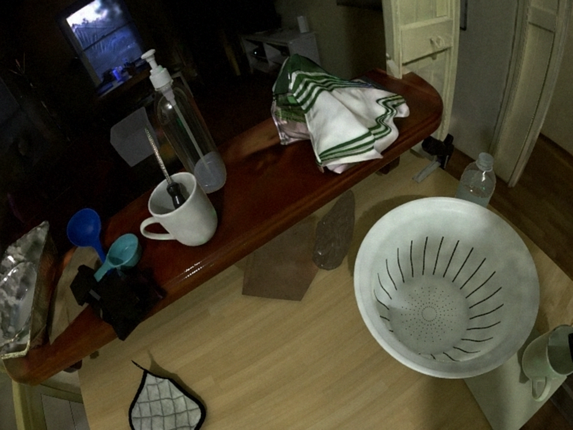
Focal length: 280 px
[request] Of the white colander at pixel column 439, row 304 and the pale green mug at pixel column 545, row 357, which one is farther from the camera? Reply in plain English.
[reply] Of the pair the pale green mug at pixel column 545, row 357 and the white colander at pixel column 439, row 304, the one farther out is the white colander.
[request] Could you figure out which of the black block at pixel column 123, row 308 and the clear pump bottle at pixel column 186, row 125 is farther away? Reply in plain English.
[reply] Of the black block at pixel column 123, row 308 and the clear pump bottle at pixel column 186, row 125, the camera is farther from the clear pump bottle.
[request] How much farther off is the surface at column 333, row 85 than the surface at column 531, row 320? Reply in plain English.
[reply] Seen from the camera, the surface at column 333, row 85 lies further off than the surface at column 531, row 320 by about 236 mm.
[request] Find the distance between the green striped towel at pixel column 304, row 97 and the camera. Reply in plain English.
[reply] Looking through the camera, the green striped towel at pixel column 304, row 97 is about 354 mm away.
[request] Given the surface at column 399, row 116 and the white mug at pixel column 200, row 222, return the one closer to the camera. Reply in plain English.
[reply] The surface at column 399, row 116 and the white mug at pixel column 200, row 222 differ in depth, and the closer of them is the white mug at pixel column 200, row 222.
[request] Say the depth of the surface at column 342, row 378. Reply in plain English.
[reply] The photo places the surface at column 342, row 378 at a depth of 394 mm.
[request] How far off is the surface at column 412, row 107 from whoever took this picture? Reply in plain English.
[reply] From where the picture was taken, the surface at column 412, row 107 is about 526 mm away.
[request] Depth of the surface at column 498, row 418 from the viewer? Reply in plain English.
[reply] Measured from the camera, the surface at column 498, row 418 is 266 mm away.
